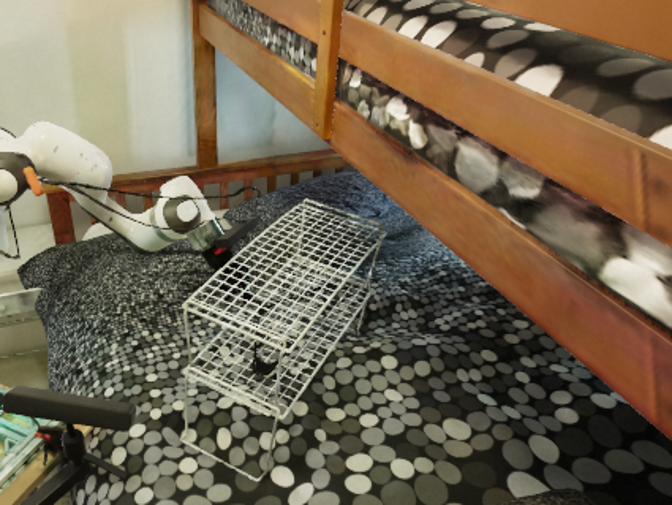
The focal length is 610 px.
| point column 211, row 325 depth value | 170 centimetres |
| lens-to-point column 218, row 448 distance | 136 centimetres |
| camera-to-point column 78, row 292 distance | 188 centimetres |
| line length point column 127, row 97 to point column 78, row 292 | 75 centimetres |
